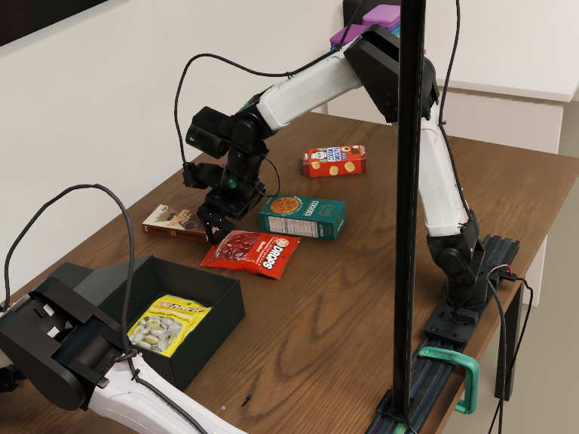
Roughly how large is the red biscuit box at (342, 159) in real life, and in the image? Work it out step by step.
Actual size: about 13.9 cm
Edges: (303, 163), (366, 158)
Size in pixels = sqrt((366 - 303)^2 + (163 - 158)^2) = 63 px
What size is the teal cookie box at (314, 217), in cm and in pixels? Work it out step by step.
Actual size: about 17.2 cm
Edges: (258, 211), (345, 221)
Size in pixels = sqrt((345 - 258)^2 + (221 - 211)^2) = 88 px
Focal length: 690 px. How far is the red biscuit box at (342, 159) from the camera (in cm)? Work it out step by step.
Depth = focal length * actual size / size in pixels = 690 * 13.9 / 63 = 152.2 cm
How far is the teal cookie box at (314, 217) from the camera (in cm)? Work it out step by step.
Depth = focal length * actual size / size in pixels = 690 * 17.2 / 88 = 134.9 cm
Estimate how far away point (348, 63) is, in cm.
94.0
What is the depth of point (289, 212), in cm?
136.4
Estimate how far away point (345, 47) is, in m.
0.961
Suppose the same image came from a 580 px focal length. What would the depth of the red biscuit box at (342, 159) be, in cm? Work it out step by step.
Depth = focal length * actual size / size in pixels = 580 * 13.9 / 63 = 128.0 cm
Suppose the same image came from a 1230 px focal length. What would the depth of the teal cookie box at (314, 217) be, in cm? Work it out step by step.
Depth = focal length * actual size / size in pixels = 1230 * 17.2 / 88 = 240.4 cm
